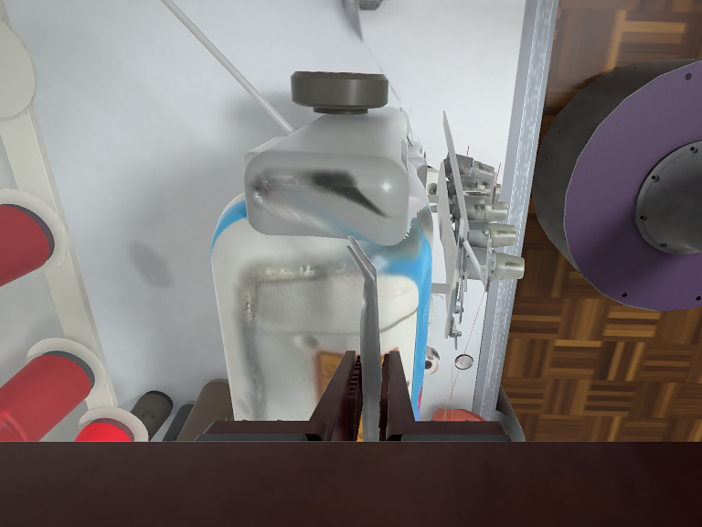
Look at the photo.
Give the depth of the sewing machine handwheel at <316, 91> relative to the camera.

From the lens, the sewing machine handwheel at <316, 91> is about 31.6 cm away.

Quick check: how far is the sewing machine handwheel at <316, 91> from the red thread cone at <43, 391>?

The segment joining the sewing machine handwheel at <316, 91> and the red thread cone at <43, 391> has a length of 33.7 cm.

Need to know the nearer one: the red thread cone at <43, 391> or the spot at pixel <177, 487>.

Out of the red thread cone at <43, 391> and the spot at pixel <177, 487>, closest to the camera is the spot at pixel <177, 487>.

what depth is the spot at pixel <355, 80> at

From the lens, the spot at pixel <355, 80> is about 31.1 cm away.

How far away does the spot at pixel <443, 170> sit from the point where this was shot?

Measured from the camera, the spot at pixel <443, 170> is 34.6 cm away.

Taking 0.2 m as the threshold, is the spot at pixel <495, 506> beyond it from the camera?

no

